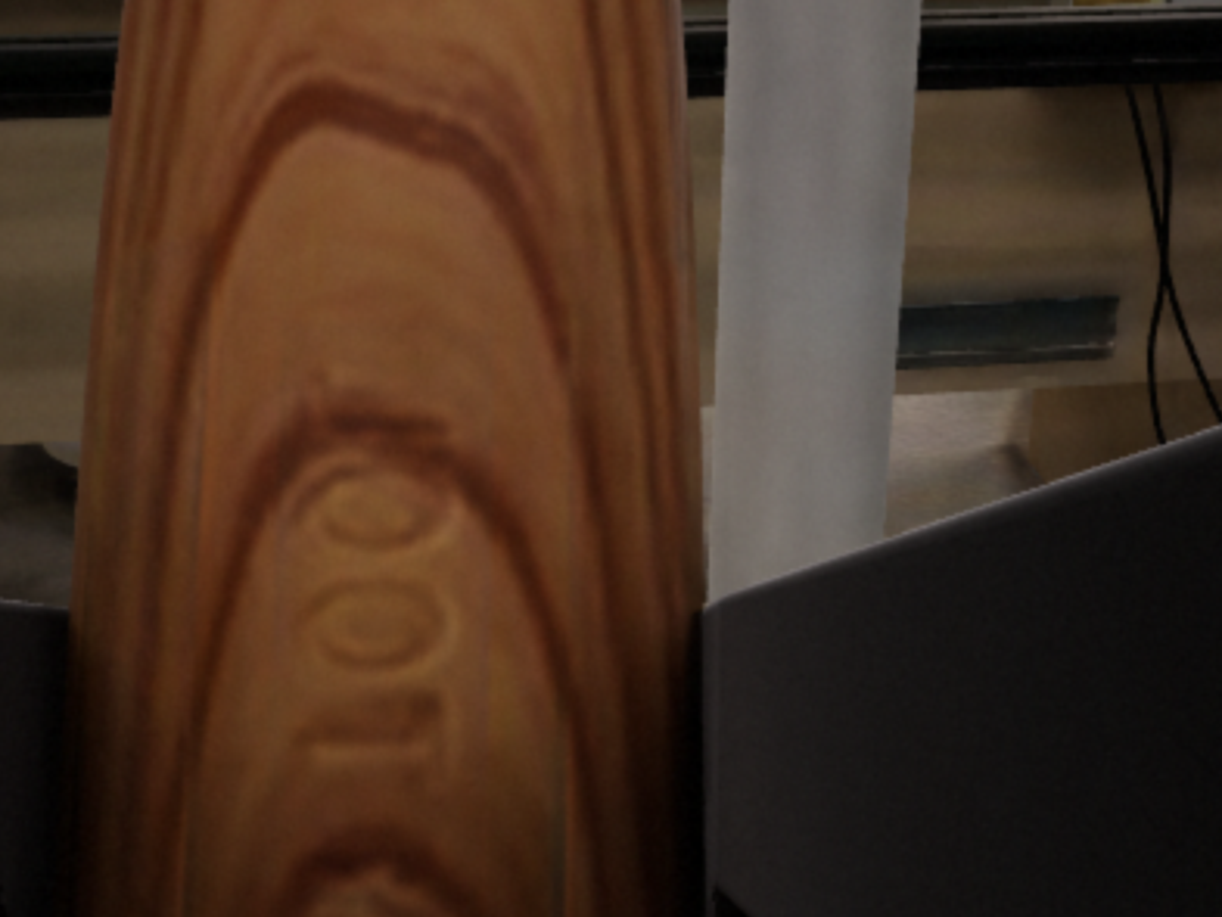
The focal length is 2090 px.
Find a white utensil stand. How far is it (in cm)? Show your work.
Position in the image: (819, 327)
Edges: (725, 106), (913, 113)
Apparent span = sqrt((913 - 725)^2 + (113 - 106)^2) = 188 px
True span: about 1.8 cm
Depth = focal length * true span / apparent span = 2090 * 1.8 / 188 = 20.0 cm
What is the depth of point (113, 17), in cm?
149.3
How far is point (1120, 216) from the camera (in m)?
1.670
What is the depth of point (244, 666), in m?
0.070
